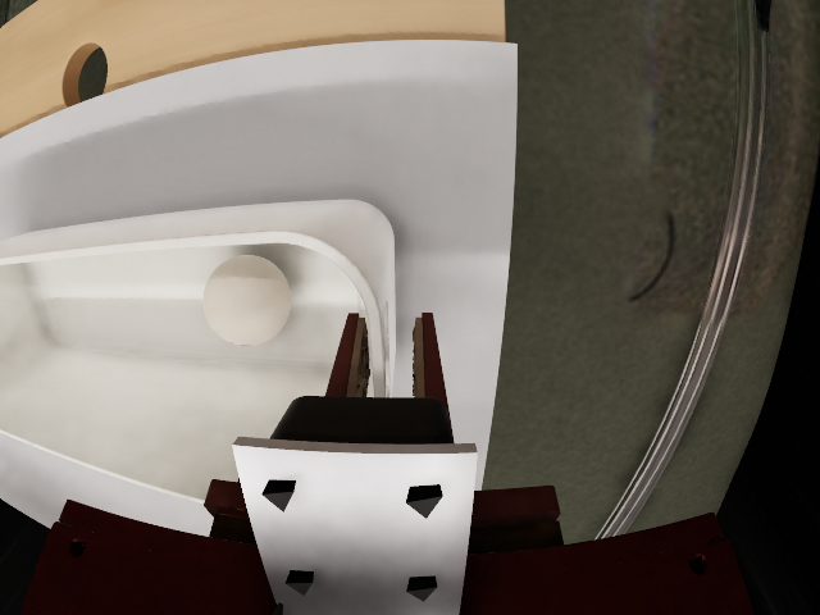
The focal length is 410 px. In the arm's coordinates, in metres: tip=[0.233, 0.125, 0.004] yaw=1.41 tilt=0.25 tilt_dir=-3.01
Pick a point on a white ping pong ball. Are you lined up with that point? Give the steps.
White ping pong ball: at (253, 283)
Spot straight below the gripper: (404, 286)
Error right in the picture ≈ -0.057 m
Error up in the picture ≈ 0.013 m
Picture right, in the arm's axes = (cos(yaw), sin(yaw)) = (cos(1.41), sin(1.41)) = (0.160, 0.987)
Picture up, in the arm's axes = (-sin(yaw), cos(yaw)) = (-0.987, 0.160)
Move = error right × picture right + error up × picture up = -0.057 × (0.160, 0.987) + 0.013 × (-0.987, 0.160) = (-0.022, -0.054) m
Goal = tip + move = (0.233, 0.125) + (-0.022, -0.054) = (0.211, 0.071) m
Length of the move = √((-0.022)² + (-0.054)²) = 0.058 m
Lined up (within 0.02 m)? 0.058 ≥ 0.02, so no
